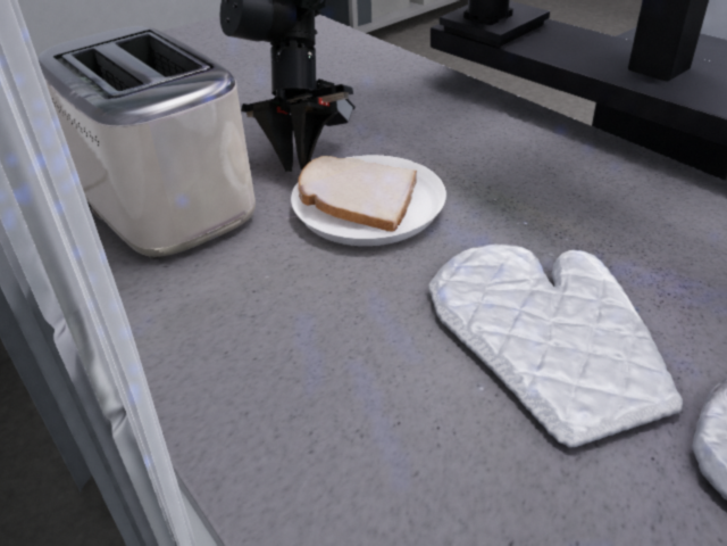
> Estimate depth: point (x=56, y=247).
0.44 meters.
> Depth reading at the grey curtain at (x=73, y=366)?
0.70 meters.
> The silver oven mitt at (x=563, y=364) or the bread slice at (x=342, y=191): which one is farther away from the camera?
The bread slice.
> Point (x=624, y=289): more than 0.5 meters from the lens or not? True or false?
True.
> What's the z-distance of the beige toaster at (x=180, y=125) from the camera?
0.68 meters.
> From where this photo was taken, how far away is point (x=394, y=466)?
0.54 meters.
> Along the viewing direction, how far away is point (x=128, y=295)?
0.72 meters.
